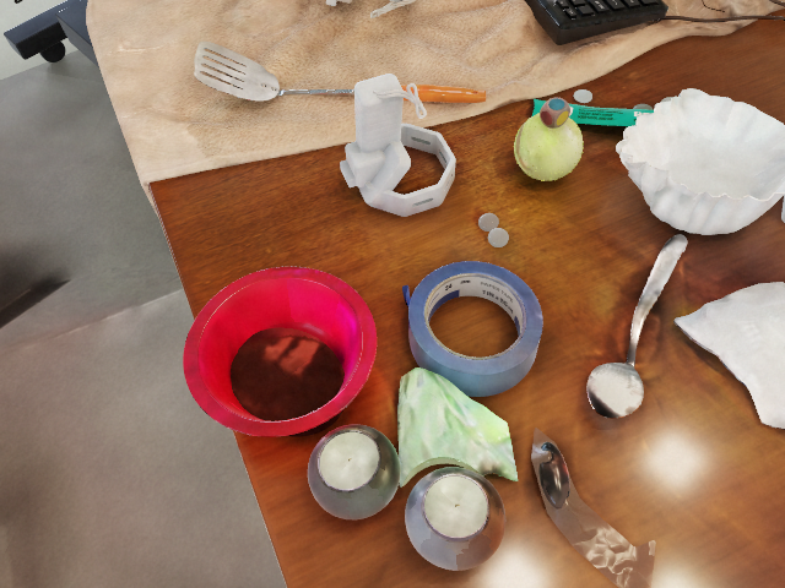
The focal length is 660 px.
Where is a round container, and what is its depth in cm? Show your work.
Location: (422, 534)
Edge pixels: (418, 481), (491, 554)
Apparent span = √((491 - 418)² + (554 - 481)²) = 103 px
Real span ≈ 6.6 cm
Depth = focal length · real span / apparent span = 660 · 6.6 / 103 = 42.3 cm
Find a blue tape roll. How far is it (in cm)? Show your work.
Location: (456, 276)
Edge pixels: (408, 337), (543, 319)
Apparent span = √((543 - 408)² + (337 - 319)²) = 136 px
Real span ≈ 10.8 cm
Depth = focal length · real span / apparent span = 660 · 10.8 / 136 = 52.4 cm
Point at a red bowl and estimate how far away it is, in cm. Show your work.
Location: (285, 349)
Edge pixels: (183, 352), (376, 352)
Apparent span = 376 - 183 = 193 px
Real span ≈ 14.7 cm
Depth = focal length · real span / apparent span = 660 · 14.7 / 193 = 50.3 cm
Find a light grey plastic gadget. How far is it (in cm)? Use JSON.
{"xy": [372, 163], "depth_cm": 60.0}
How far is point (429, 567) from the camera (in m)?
0.464
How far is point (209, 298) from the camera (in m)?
0.588
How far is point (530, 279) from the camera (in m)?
0.589
